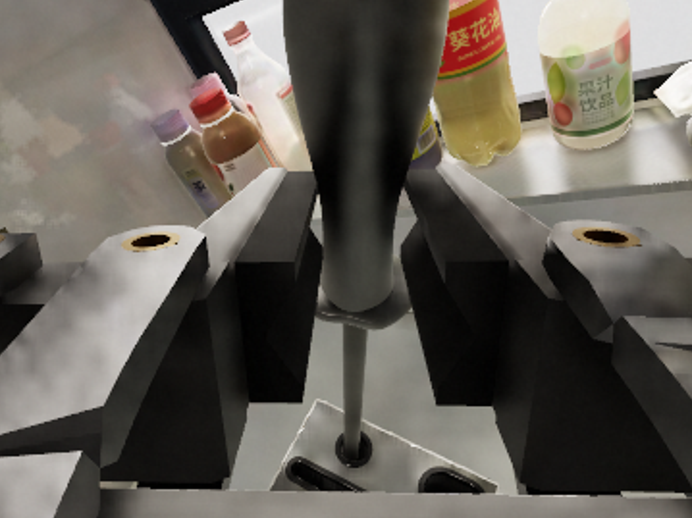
depth of the brown bottle at (x=228, y=139) -> 51.1 centimeters
Tell me the distance from the viewpoint to the fruit juice bottle at (x=602, y=29). -> 38.2 centimeters
What's the distance from my viewpoint to the spot at pixel (x=438, y=438)? -> 46.6 centimeters
